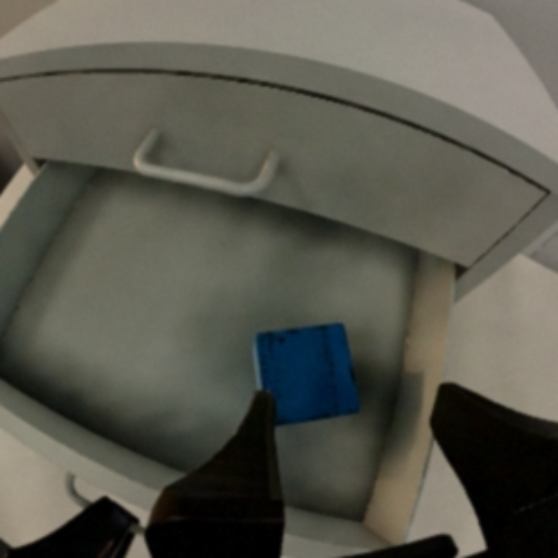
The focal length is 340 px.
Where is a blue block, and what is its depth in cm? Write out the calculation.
Pixel: (325, 372)
Endpoints: (256, 381), (351, 365)
Size in pixels = sqrt((351 - 256)^2 + (381 - 365)^2) = 96 px
Physical size: about 5.1 cm
Distance from the camera = focal length * physical size / size in pixels = 340 * 5.1 / 96 = 18.1 cm
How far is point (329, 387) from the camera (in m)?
0.166
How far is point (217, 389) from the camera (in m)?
0.213
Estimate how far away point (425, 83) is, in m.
0.096
